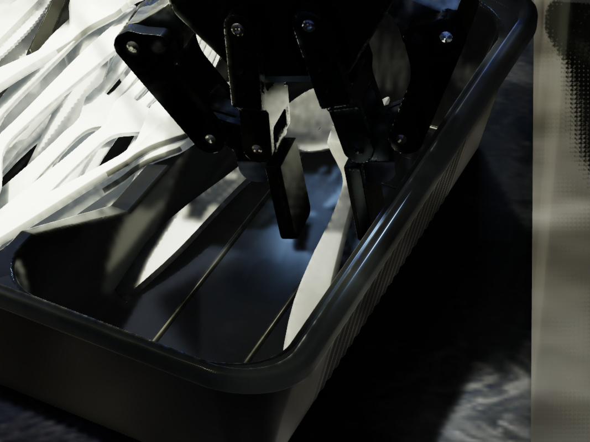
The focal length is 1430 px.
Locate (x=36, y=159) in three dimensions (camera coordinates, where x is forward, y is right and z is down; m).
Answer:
(0.576, -0.104, -0.025)

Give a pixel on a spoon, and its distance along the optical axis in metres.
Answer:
(194, 220), 0.572 metres

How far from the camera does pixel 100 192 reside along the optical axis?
0.57m

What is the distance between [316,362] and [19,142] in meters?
0.20

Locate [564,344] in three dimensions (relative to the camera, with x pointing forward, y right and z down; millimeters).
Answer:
(348, 65, 30)

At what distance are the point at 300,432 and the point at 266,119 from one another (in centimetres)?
11.7

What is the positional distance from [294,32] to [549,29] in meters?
0.09

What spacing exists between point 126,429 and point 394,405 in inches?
3.77

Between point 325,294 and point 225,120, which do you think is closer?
point 325,294

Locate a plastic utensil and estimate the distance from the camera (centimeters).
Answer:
(83, 68), 60.0 centimeters

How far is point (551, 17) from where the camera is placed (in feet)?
1.64

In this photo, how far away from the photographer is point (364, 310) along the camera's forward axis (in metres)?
0.53

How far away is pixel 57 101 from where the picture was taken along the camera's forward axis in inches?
23.19

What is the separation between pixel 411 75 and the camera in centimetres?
50.4

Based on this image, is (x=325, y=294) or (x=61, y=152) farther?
(x=61, y=152)

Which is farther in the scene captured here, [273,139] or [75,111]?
[75,111]

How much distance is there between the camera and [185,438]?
48.7cm

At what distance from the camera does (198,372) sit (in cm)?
43.8

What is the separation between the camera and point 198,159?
0.59m
